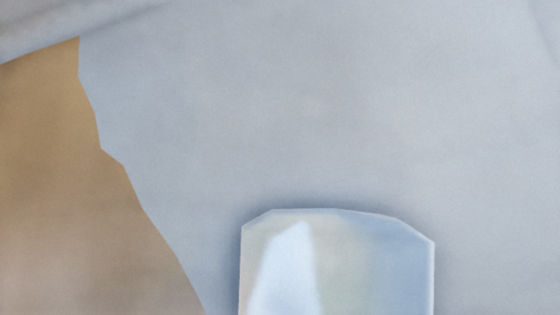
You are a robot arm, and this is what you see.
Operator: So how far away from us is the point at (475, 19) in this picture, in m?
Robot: 0.108
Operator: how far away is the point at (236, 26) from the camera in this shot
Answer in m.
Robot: 0.104
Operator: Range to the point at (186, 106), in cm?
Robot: 10.2
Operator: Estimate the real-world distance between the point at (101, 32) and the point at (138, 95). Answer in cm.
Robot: 2.5
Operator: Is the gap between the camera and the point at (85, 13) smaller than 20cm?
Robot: yep
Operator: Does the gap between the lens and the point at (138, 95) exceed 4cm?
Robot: yep
